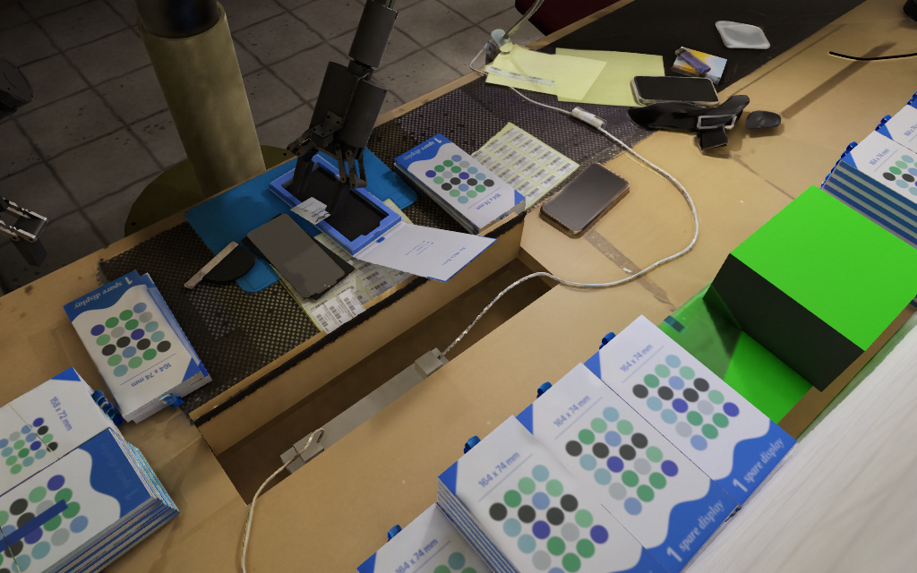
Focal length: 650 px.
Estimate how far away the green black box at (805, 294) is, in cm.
83.8
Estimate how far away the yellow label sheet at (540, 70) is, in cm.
130.0
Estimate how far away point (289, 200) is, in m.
1.040
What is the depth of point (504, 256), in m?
1.014
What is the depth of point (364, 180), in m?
0.988
